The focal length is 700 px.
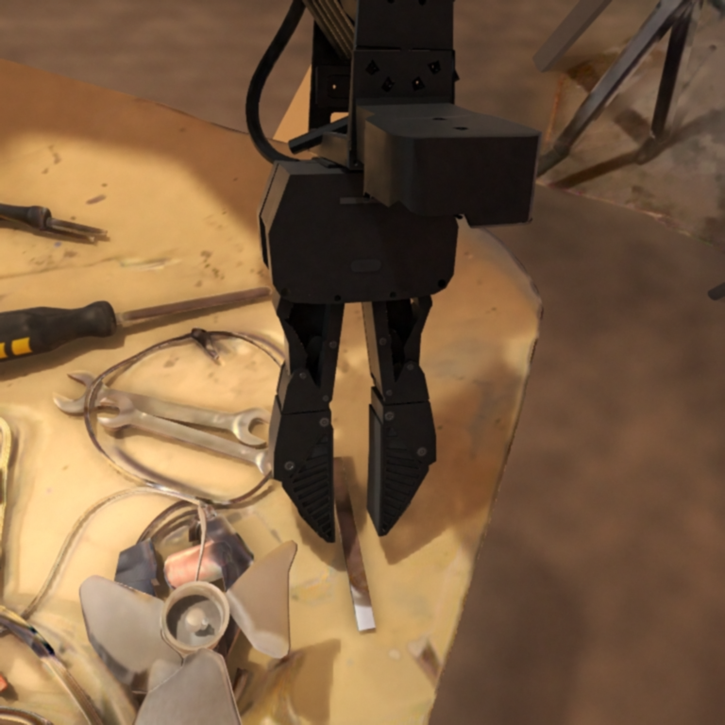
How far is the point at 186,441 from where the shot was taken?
398 mm

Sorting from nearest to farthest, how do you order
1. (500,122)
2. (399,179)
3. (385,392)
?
(399,179), (500,122), (385,392)

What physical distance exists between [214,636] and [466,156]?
0.22m

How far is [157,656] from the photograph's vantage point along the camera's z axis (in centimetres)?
28.8

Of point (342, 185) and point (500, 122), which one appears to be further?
point (342, 185)

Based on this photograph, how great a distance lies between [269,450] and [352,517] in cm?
6.9

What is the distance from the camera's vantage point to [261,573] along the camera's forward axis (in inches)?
11.82

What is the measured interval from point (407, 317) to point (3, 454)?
0.23 meters

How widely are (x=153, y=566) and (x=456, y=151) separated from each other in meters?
0.26

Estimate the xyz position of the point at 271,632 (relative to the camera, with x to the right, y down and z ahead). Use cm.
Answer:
(-3.8, 11.4, 29.7)

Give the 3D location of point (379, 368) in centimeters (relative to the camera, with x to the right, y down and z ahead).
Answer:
(0.8, 0.3, 33.3)

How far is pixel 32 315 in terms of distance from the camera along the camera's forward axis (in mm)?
400

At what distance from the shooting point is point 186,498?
381 mm

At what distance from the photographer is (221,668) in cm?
27.4

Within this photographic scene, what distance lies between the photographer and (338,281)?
297mm

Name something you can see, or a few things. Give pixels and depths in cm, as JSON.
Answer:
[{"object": "flat narrow strip", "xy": [350, 547], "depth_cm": 38.4}, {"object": "silver wrench", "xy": [187, 433], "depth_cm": 40.0}, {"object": "fan motor", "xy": [177, 685], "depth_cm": 28.3}]

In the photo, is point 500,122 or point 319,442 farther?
point 319,442

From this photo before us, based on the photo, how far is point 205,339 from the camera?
1.411ft
